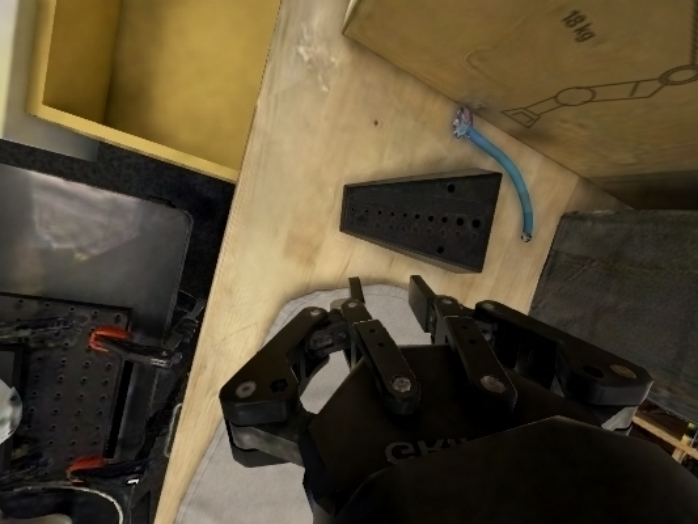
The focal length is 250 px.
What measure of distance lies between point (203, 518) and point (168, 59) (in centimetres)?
63.1

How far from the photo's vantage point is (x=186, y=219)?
0.36m

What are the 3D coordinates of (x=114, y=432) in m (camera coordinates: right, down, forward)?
(-0.353, 0.258, 0.371)

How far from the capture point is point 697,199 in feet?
1.22

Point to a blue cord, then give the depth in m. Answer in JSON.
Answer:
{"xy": [515, 174], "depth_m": 0.362}

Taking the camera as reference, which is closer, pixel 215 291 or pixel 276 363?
pixel 276 363

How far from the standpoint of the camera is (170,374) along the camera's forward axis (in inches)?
43.38

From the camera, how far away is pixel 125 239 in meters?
0.34

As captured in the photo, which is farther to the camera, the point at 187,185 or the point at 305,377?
the point at 187,185

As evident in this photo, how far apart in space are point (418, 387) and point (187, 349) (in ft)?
4.33

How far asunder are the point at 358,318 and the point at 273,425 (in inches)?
2.01

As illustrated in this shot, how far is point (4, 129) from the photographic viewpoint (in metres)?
0.24

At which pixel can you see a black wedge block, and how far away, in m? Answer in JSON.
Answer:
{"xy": [381, 214], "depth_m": 0.300}

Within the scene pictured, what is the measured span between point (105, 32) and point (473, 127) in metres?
0.49

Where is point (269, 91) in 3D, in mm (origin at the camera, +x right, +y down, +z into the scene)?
(-83, -176, 257)

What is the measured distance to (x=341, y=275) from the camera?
32.5 centimetres

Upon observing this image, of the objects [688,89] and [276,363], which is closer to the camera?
[276,363]

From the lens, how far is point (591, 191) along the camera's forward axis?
1.423 ft

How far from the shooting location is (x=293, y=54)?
0.844 ft
